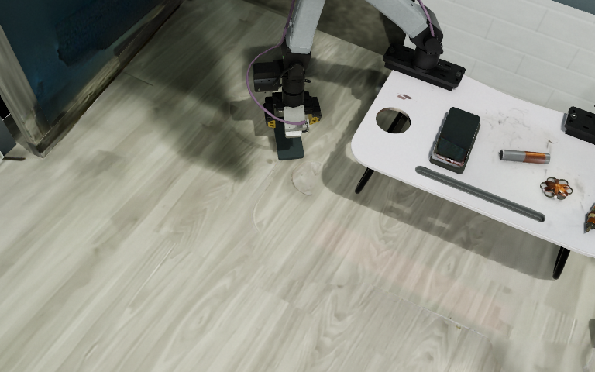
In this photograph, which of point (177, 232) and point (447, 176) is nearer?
point (447, 176)

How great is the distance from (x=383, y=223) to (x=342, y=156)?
0.24m

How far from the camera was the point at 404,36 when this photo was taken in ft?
6.09

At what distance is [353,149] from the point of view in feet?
4.11

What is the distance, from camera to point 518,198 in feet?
3.92

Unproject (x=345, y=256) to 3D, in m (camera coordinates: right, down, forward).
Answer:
(0.120, 0.174, 1.376)

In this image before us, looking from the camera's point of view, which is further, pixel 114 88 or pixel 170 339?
pixel 114 88

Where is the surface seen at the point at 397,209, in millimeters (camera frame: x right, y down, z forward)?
(265, 62, 1461)

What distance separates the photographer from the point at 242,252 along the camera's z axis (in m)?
1.37

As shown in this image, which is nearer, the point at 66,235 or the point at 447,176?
the point at 447,176

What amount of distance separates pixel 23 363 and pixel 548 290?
1.22 meters

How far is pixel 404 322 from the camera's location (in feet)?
4.21

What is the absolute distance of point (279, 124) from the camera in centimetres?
159.6

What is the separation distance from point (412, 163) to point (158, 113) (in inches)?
30.70

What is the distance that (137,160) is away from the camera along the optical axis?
4.973 feet

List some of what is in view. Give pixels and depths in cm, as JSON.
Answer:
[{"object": "orange flower shaped trinket", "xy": [558, 190], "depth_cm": 118.9}, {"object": "small cylinder", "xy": [515, 153], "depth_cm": 123.5}, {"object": "phone", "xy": [462, 131], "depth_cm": 125.5}]

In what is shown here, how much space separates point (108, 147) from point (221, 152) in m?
0.31

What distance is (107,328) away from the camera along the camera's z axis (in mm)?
1245
